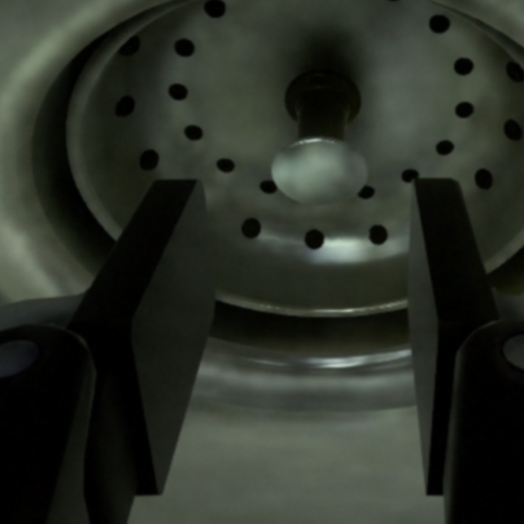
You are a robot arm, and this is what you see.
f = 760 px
Which way to point [406, 11] from the tool tip, left or right?
right
With a tolerance of 20mm, is the gripper pointed at point [327, 397]?
no
How much farther forward along the approach axis is point [406, 11] than the fingertips? In mm, please.
29
Does the TCP fall short of point [327, 397] after 60mm along its heading?
no
